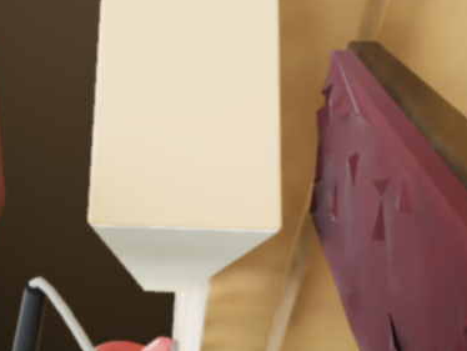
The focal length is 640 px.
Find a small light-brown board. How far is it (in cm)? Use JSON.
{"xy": [166, 168], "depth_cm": 6.2}
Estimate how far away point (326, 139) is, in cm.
7.0
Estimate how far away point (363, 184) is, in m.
0.059
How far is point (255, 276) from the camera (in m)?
0.155
